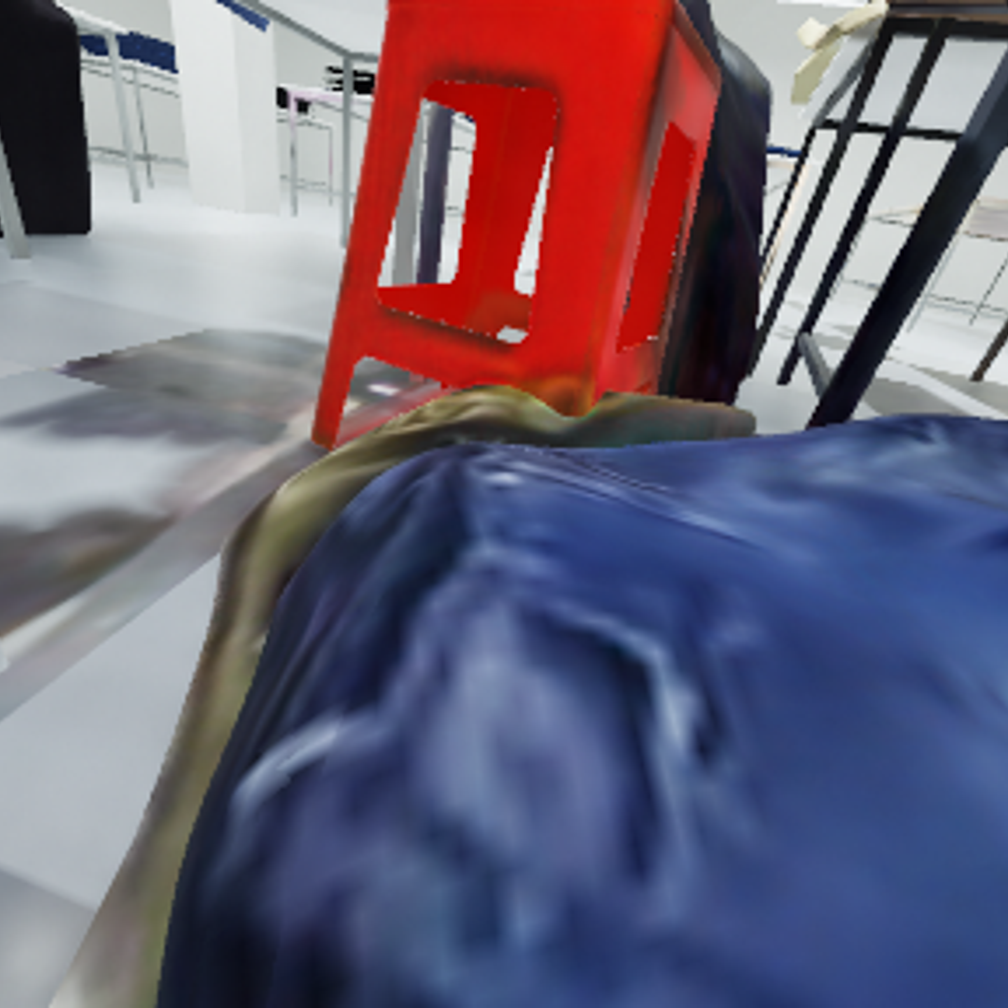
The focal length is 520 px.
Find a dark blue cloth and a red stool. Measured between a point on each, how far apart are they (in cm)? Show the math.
Dark blue cloth: pixel (190, 904), depth ≈ 18.1 cm
Red stool: pixel (649, 99), depth ≈ 42.1 cm
Offset across the image ≈ 52.4 cm
Depth offset = 42.1 - 18.1 = 24.0 cm
Total distance = √(offset across the image² + depth offset²) = √(52.4² + 24.0²) = 57.6 cm
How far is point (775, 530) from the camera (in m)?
0.32
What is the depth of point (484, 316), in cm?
86.7
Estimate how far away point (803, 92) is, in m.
1.71
